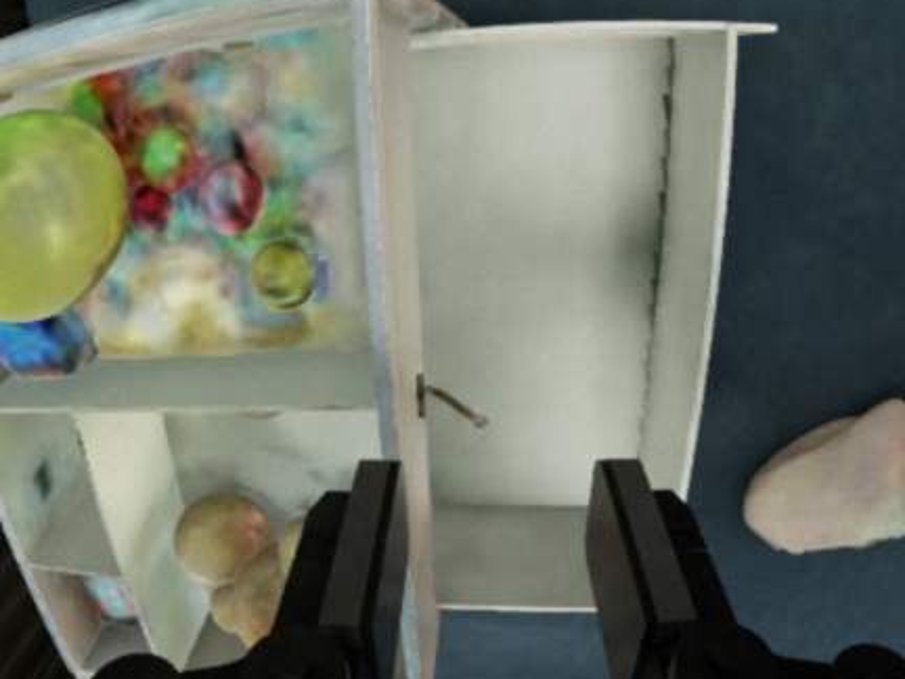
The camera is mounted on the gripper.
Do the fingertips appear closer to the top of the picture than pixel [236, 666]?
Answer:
Yes
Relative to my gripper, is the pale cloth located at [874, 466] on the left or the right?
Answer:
Right
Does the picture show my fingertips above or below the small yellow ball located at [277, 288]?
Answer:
Below
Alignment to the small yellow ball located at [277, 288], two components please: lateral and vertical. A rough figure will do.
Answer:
Left 5 centimeters, up 2 centimeters
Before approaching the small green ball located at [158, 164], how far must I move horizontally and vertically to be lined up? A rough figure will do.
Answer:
Left 7 centimeters, up 5 centimeters
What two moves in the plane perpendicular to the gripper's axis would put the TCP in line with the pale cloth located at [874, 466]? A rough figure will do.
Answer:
Right 26 centimeters, down 17 centimeters
